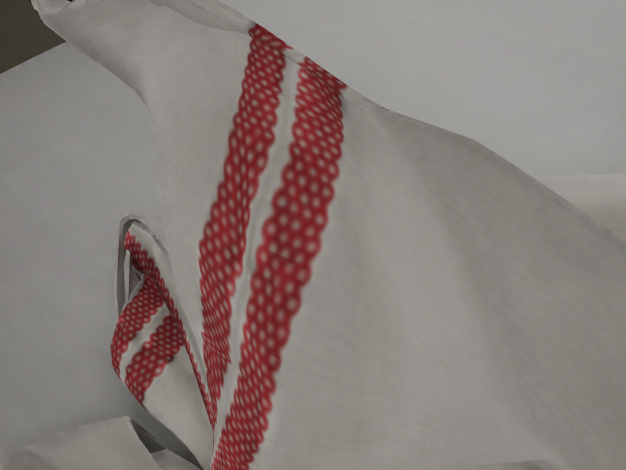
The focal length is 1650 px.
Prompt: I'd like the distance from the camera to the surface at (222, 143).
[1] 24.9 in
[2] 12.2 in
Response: [2] 12.2 in

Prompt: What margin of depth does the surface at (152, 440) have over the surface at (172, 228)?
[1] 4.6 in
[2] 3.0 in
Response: [2] 3.0 in

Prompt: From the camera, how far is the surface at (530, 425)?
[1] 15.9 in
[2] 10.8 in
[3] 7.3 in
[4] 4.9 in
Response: [2] 10.8 in

